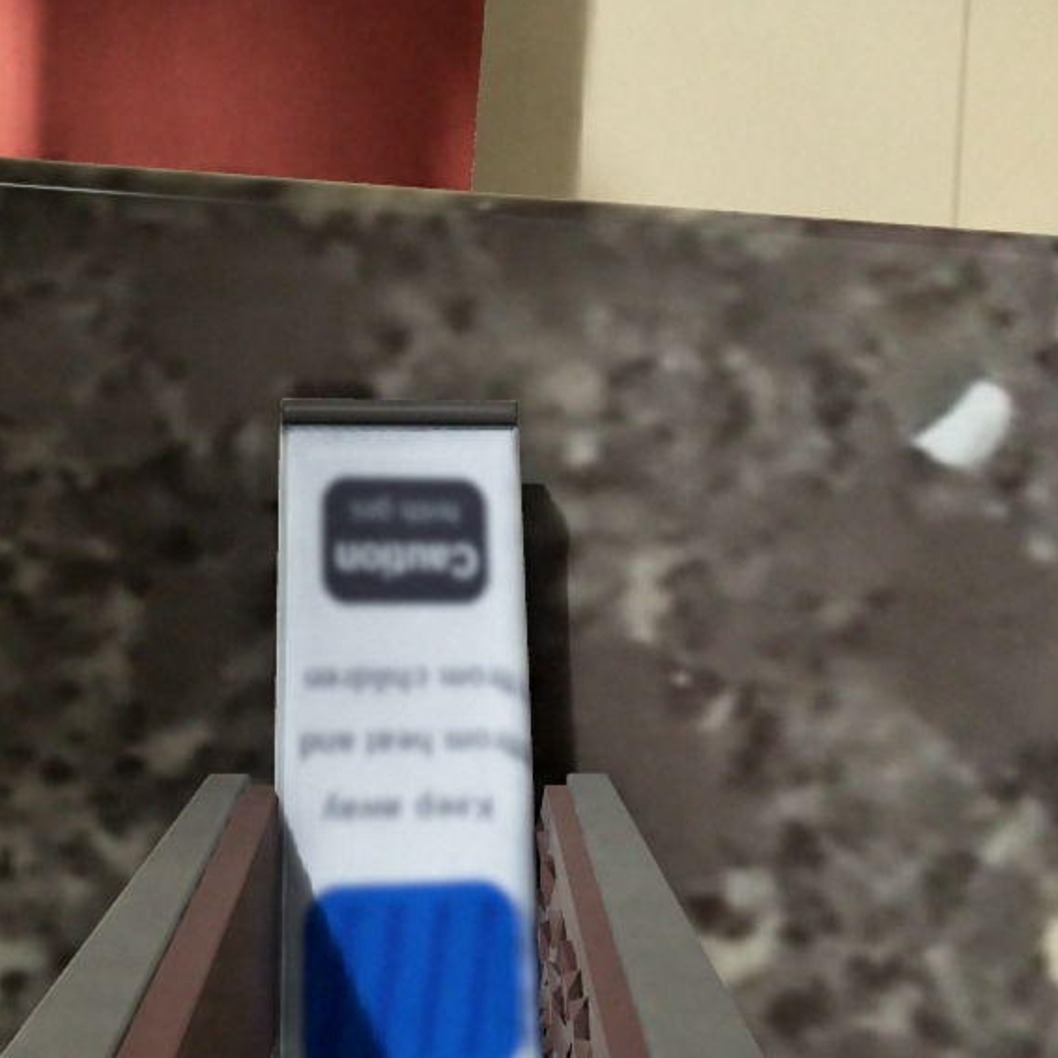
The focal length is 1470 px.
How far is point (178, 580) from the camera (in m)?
0.142
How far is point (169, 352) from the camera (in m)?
0.143
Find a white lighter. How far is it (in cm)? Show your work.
Location: (365, 791)
Edge pixels: (274, 728), (530, 728)
Size in the image = 530 - 274 = 256 px
True size: about 2.1 cm
Depth = focal length * true size / size in the image = 1470 * 2.1 / 256 = 12.1 cm
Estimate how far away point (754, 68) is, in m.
0.959
